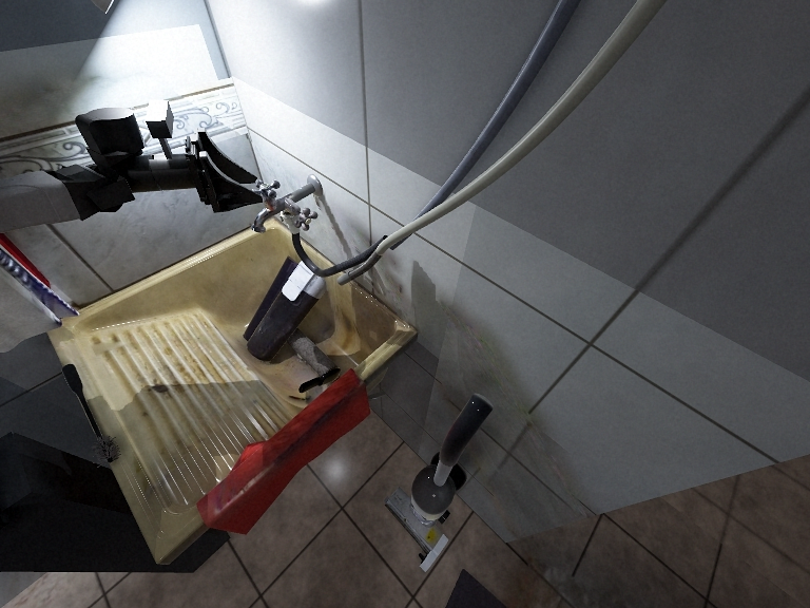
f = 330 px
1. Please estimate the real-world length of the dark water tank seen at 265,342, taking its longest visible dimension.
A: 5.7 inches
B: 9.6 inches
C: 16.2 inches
B: 9.6 inches
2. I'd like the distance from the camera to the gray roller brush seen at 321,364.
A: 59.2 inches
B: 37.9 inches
B: 37.9 inches
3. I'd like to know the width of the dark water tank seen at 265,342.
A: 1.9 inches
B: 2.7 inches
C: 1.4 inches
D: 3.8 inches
D: 3.8 inches
